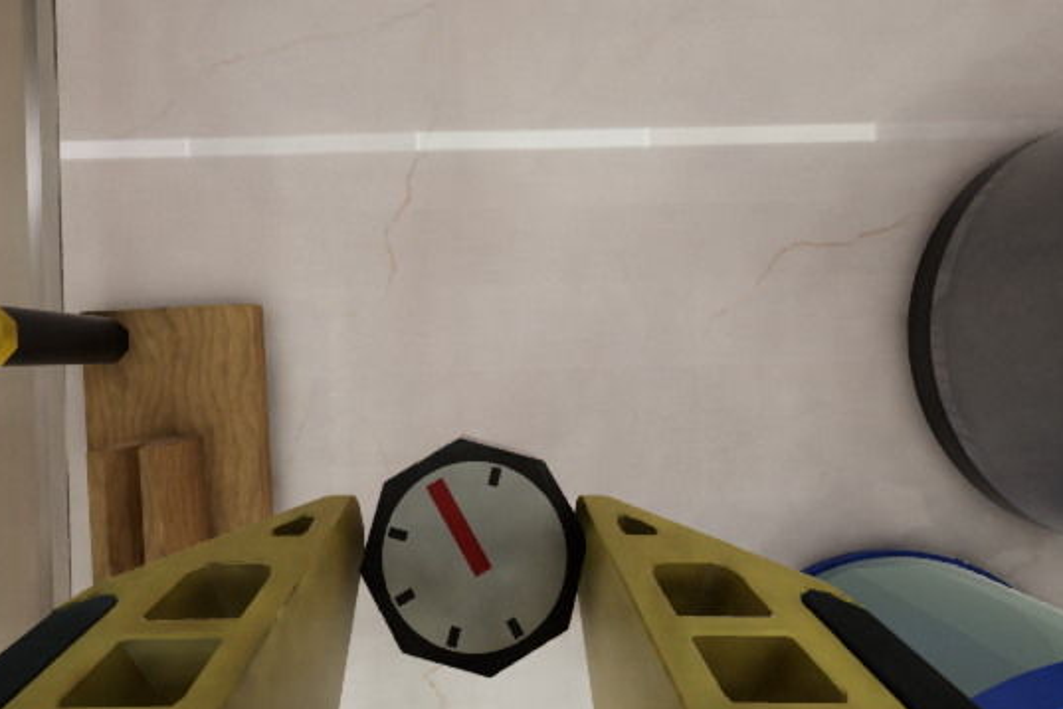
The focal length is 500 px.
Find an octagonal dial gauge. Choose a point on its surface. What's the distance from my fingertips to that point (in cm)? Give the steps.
Where the fingertips would meet: at (475, 505), depth ≈ 8.9 cm
Octagonal dial gauge: at (505, 543), depth ≈ 7.9 cm
Forward = object depth - fingertip depth = 7.9 - 8.9 = -1.0 cm
Right of the fingertips ≈ 0.5 cm
Down from the fingertips ≈ 0.3 cm
Straight-line distance = √(forward² + right² + down²) = √((-1.0)² + 0.5² + 0.3²) = 1.2 cm
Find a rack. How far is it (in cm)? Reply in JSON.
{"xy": [149, 414], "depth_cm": 26.4}
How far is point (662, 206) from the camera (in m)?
0.28
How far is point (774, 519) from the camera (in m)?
0.28
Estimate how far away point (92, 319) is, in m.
0.24
